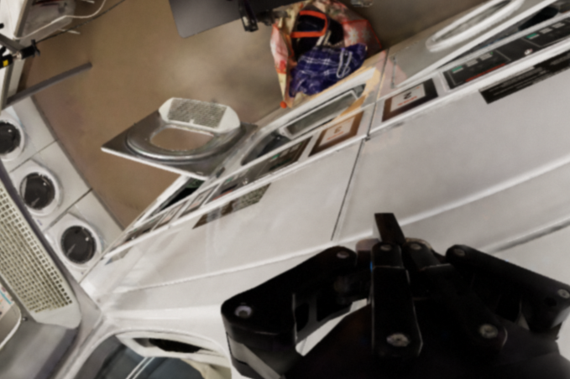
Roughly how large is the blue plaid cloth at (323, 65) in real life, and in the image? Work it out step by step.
Physical span ≈ 39.1 cm
Opposite edges: (288, 85), (364, 43)
Span in pixels = √((364 − 288)² + (85 − 43)²) = 87 px
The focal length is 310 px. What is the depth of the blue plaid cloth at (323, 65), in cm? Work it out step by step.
Depth = focal length × physical span ÷ span in pixels = 310 × 39.1 ÷ 87 = 139.3 cm
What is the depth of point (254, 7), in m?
0.52
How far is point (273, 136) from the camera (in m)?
1.36
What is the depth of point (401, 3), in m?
1.34
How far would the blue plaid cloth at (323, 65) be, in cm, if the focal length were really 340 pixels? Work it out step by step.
Depth = focal length × physical span ÷ span in pixels = 340 × 39.1 ÷ 87 = 152.8 cm
